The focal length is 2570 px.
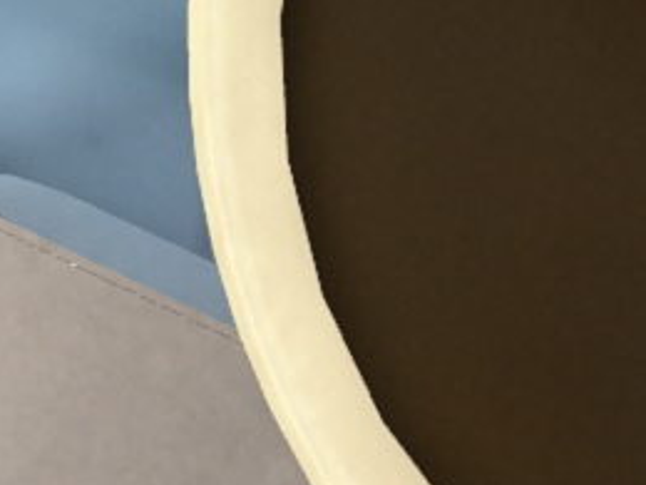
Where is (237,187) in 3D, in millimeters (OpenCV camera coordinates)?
(-9, -6, 267)

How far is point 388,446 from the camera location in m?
0.284

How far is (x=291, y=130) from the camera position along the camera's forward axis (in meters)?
0.285

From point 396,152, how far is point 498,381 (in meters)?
0.028

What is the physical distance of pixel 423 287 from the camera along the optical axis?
0.286 m

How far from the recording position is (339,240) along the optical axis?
0.937 feet

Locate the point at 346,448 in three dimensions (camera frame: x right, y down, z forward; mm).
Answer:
(2, 22, 272)

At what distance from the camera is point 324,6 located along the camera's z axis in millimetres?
285

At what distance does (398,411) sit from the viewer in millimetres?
286

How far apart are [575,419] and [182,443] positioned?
446 mm

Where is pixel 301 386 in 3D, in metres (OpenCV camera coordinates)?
(-0.002, 0.015, 0.268)

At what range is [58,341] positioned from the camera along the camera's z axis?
0.725 metres

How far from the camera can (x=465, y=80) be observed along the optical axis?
28.5 centimetres

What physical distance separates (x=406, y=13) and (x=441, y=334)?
36mm

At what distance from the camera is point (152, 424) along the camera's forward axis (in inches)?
28.56
